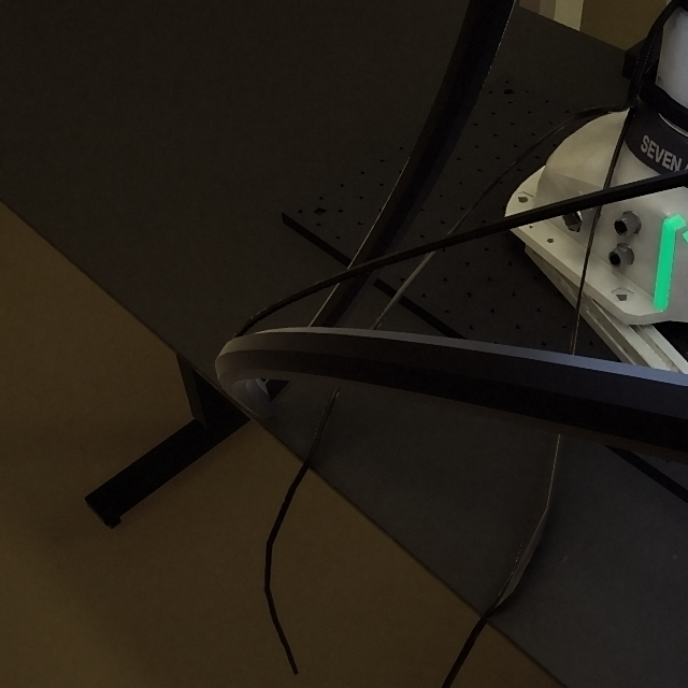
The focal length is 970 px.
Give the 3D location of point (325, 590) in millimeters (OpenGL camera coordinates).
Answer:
(-32, -414, -1619)

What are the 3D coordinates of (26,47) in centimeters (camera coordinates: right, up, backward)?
(-36.3, 33.9, -110.3)

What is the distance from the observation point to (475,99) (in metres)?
0.365

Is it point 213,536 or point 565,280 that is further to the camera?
point 213,536

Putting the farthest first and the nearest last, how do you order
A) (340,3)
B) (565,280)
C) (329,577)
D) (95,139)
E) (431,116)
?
(329,577) > (340,3) > (95,139) > (565,280) > (431,116)

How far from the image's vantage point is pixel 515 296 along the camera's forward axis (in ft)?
2.544

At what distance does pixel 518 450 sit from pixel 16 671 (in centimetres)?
117.3

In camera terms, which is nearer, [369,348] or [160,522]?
[369,348]

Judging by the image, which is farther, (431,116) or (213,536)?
(213,536)

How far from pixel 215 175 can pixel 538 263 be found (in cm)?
32.5

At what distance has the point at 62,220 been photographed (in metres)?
0.889

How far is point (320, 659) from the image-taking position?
1.538 metres

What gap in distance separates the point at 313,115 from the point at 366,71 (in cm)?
9.5

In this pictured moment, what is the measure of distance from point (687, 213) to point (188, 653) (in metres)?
1.184

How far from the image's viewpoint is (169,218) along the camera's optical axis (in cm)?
88.3

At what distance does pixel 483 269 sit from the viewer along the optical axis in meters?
0.797

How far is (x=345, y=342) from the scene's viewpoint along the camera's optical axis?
33.5cm

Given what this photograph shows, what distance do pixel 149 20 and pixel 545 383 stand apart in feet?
3.264

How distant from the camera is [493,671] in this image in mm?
1509

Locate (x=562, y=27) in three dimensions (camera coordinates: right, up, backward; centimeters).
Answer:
(24.2, 35.1, -106.9)

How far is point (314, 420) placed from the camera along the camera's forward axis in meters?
0.715

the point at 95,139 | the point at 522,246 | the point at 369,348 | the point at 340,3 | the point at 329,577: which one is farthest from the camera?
the point at 329,577

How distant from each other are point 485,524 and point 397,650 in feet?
3.171
